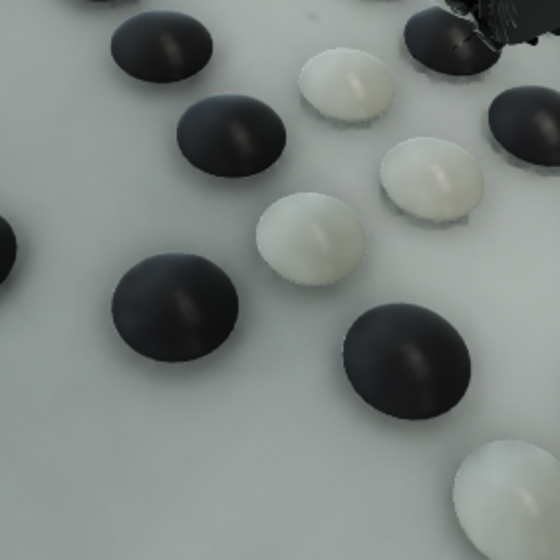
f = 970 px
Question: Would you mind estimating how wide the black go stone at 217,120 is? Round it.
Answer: 0.02 meters.

